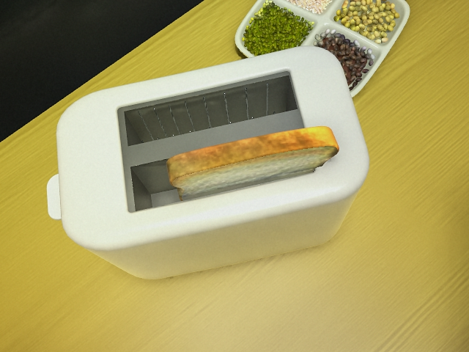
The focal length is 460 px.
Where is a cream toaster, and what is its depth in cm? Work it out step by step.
Location: (175, 238)
Endpoints: (47, 203), (362, 134)
Span in the image = √((362 - 47)² + (203 - 134)²) = 322 px
Actual span ≈ 24.6 cm
Distance = focal length × actual span / span in the image = 460 × 24.6 / 322 = 35.1 cm
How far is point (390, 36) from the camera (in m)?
0.527
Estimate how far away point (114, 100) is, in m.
0.348
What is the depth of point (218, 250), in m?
0.382
